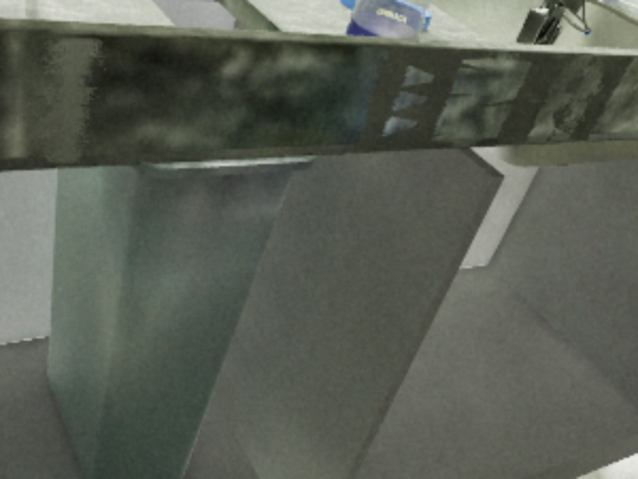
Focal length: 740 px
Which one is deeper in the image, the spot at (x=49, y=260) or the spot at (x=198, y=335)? The spot at (x=49, y=260), I'd say.
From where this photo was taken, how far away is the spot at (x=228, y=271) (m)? Its depth is about 0.939 m.
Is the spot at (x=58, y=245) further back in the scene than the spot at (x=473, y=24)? No
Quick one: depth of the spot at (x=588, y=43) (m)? I'd estimate 1.528 m.
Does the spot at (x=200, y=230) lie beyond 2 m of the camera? No
